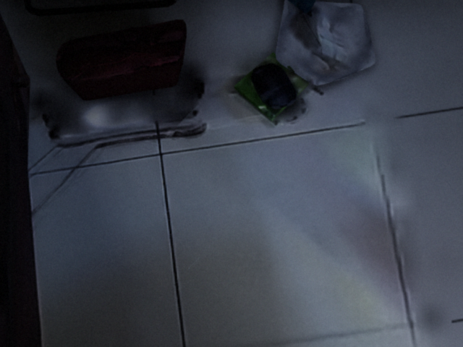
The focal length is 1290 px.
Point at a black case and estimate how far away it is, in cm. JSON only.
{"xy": [278, 96], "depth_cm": 239.3}
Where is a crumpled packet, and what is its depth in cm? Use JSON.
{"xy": [325, 46], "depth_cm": 246.1}
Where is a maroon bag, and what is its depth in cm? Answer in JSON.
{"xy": [116, 58], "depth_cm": 237.3}
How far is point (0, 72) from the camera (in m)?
2.235
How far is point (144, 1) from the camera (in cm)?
252.0
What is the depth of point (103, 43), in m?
2.384
